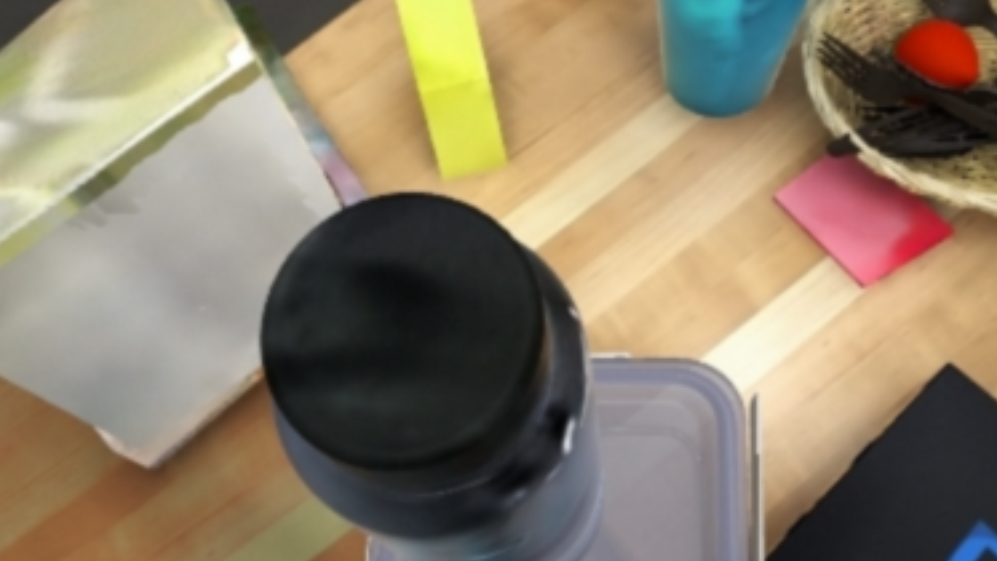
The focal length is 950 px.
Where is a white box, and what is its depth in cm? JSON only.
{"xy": [62, 249], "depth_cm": 33.3}
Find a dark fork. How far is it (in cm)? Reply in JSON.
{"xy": [878, 78], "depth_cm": 47.4}
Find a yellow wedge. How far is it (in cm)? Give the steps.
Position in the image: (458, 84)
Edge pixels: (417, 80), (486, 62)
Size in the image = √((486 − 417)² + (80 − 62)²) = 71 px
Actual size ≈ 3.8 cm
Distance from the camera = focal length × actual size / size in the image = 950 × 3.8 / 71 = 50.8 cm
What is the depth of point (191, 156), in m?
0.338
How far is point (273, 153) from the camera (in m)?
0.362
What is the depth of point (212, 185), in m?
0.355
